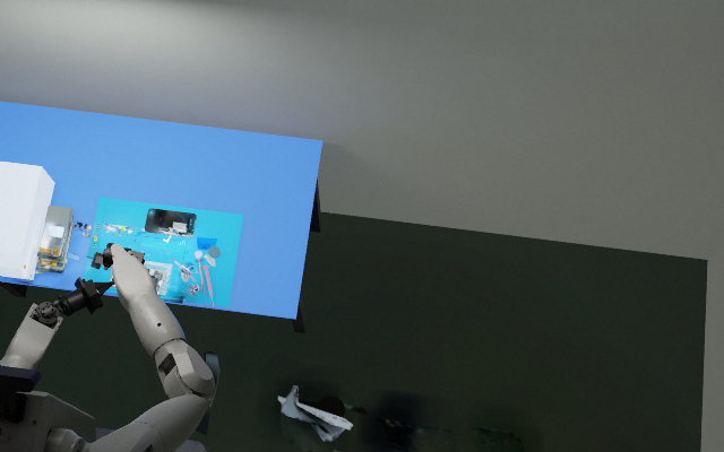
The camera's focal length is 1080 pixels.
From the lens, the crumpled paper at <326, 436> is about 355 centimetres away.
Looking through the camera, the bubble wrap sheet at <160, 266> is about 314 centimetres away.
Compared with the spot at pixel <131, 444>, the spot at pixel <160, 251> is farther from the lens by 82 centimetres.
The blue repair mat at <110, 214> sits 318 centimetres from the camera.
